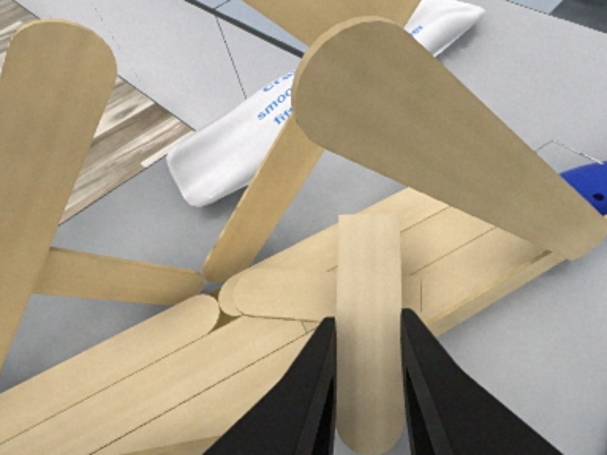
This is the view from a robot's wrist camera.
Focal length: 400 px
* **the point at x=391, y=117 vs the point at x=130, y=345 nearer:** The point at x=391, y=117
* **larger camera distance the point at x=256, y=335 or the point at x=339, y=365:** The point at x=256, y=335
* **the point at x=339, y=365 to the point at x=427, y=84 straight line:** 8.5 centimetres
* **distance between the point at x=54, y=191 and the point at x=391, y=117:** 9.5 centimetres
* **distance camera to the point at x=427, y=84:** 5.4 centimetres
